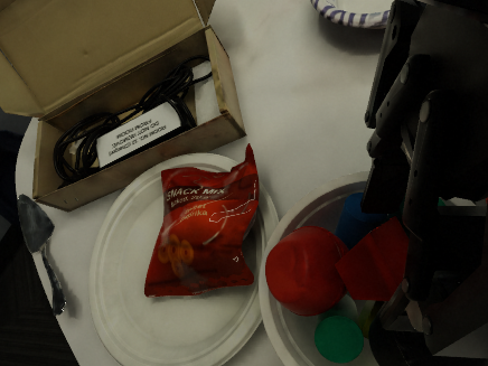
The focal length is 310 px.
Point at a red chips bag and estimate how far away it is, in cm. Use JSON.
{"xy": [219, 202], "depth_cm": 26.1}
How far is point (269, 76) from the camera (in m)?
0.346
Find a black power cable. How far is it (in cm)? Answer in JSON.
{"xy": [81, 172], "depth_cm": 36.2}
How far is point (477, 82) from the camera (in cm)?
7.6
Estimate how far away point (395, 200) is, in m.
0.181
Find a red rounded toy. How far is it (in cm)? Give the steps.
Pixel: (291, 277)
Edge pixels: (278, 302), (341, 239)
Size in the image = √((341 - 278)² + (302 - 239)²) = 89 px
Actual size ≈ 5.9 cm
Distance from the camera = focal length · actual size / size in the image = 310 · 5.9 / 89 = 20.6 cm
